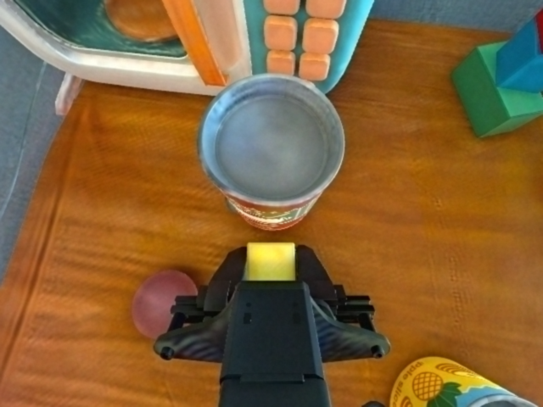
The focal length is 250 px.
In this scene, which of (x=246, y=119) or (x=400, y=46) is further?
(x=400, y=46)

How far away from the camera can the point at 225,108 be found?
0.422ft

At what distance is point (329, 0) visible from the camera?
0.12 meters

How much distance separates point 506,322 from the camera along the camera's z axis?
17.4 cm

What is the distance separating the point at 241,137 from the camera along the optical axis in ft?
0.42

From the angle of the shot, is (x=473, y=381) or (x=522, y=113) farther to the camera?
(x=522, y=113)

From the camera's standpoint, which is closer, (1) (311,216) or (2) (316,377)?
(2) (316,377)

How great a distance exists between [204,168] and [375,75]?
182 mm

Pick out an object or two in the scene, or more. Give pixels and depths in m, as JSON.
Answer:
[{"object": "tomato sauce can", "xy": [268, 178], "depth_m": 0.123}, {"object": "blue cube", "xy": [518, 70], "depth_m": 0.163}, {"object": "green block", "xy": [478, 85], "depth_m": 0.191}]

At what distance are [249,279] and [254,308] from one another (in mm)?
64

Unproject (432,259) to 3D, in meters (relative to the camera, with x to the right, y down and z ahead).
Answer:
(0.116, 0.041, 0.183)

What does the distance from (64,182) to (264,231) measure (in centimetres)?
16.0

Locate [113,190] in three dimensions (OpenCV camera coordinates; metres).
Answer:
(-0.122, -0.010, 0.197)

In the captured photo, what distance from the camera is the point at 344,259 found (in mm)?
184

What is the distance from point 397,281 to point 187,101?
216 millimetres

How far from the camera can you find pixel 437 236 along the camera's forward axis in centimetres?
18.7

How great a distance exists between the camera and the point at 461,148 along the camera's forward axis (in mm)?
202

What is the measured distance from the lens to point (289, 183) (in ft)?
0.40
